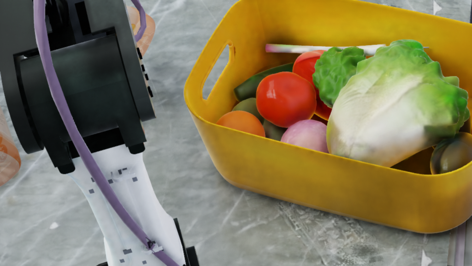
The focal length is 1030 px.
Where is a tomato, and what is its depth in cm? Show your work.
Pixel: (288, 107)
Endpoints: (256, 99), (316, 99)
Size in the image = 316 - 256 = 60 px
True size ≈ 6.5 cm
Depth = focal length · true size / size in the image = 1030 · 6.5 / 60 = 111.6 cm
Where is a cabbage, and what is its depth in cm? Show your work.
Pixel: (396, 89)
Endpoints: (326, 134), (451, 76)
Size in the image = √((451 - 326)² + (134 - 76)²) = 138 px
True size ≈ 14.1 cm
Depth = focal length · true size / size in the image = 1030 · 14.1 / 138 = 105.2 cm
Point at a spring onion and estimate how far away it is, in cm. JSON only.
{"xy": [284, 49], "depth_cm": 118.2}
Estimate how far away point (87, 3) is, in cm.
70.2
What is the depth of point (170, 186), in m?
1.143
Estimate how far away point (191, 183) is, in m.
1.142
